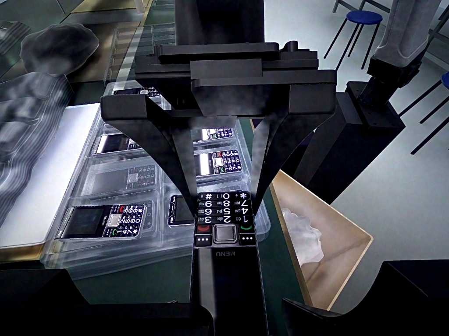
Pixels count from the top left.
- fingertip-to-point (50, 182) distance: 41.5cm
- point (114, 211) left-right relation to gripper: left
- TCP advance needed to reach point (12, 254): 13.8cm
- point (114, 211) approach depth from the fingertips: 15.3cm
